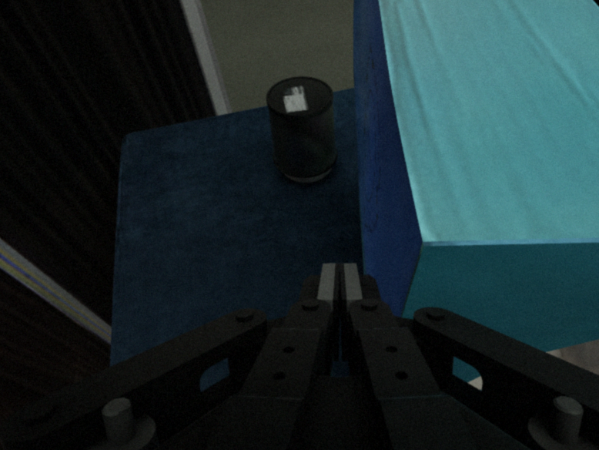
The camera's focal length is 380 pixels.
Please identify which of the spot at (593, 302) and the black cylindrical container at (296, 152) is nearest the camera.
The spot at (593, 302)

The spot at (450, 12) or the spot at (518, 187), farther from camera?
The spot at (450, 12)

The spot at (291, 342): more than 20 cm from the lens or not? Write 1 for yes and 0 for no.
0

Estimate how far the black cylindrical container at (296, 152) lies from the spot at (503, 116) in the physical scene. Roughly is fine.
Approximately 37 cm

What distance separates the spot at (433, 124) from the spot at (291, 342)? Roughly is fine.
Approximately 8 cm

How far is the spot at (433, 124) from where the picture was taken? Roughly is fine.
Approximately 12 cm

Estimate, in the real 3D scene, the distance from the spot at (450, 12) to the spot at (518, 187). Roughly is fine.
Approximately 10 cm

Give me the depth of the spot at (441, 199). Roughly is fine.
Approximately 10 cm

